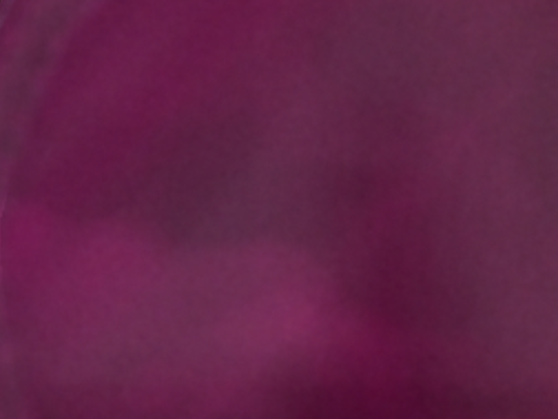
Input: How much distance separates the camera from the surface at (328,264)?
A: 80 mm
B: 117 mm
Output: A
Input: Is the camera more than 60 mm away from the surface at (34,318)?
A: Yes
B: No
Output: A
Input: Would you say the surface at (136,120) sits under 180 mm away from the camera?
A: Yes
B: No
Output: A
Input: Find the distance between the surface at (262,309) and the camera.
A: 126 mm
B: 52 mm
C: 81 mm
D: 34 mm
Output: C
Input: What is the depth value of the surface at (474,138)?
A: 117 mm
B: 180 mm
C: 77 mm
Output: C
Input: Camera-to-surface at (129,256) range?
A: 83 mm
B: 142 mm
Output: A
